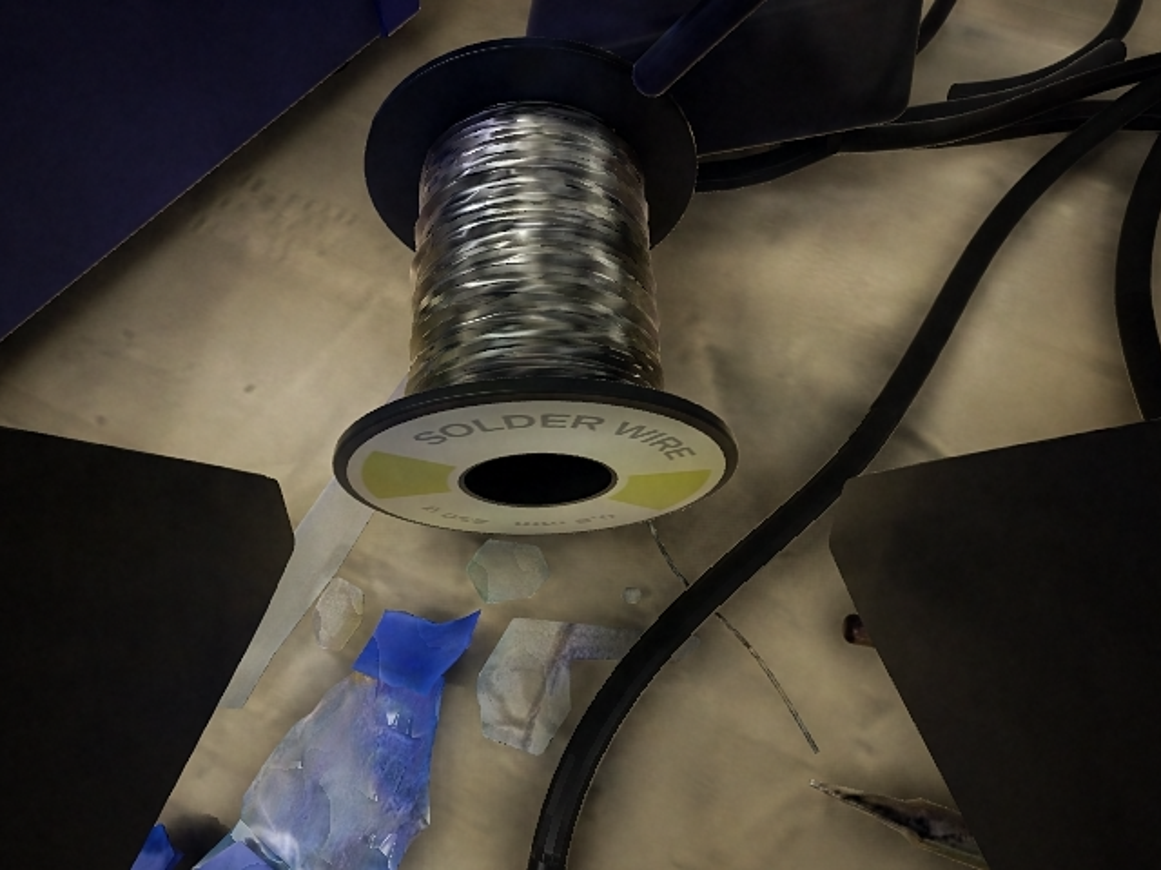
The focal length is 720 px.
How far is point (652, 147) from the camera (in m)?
0.11
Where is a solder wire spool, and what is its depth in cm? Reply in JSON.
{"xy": [528, 396], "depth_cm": 7.7}
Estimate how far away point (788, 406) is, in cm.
13.6
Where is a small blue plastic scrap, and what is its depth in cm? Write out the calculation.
Location: (367, 787)
Edge pixels: (304, 716), (428, 804)
Span in pixels = √((428 − 304)² + (804 − 716)²) = 152 px
Physical span ≈ 2.4 cm
Depth = focal length × physical span ÷ span in pixels = 720 × 2.4 ÷ 152 = 11.4 cm
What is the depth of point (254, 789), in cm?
10.6
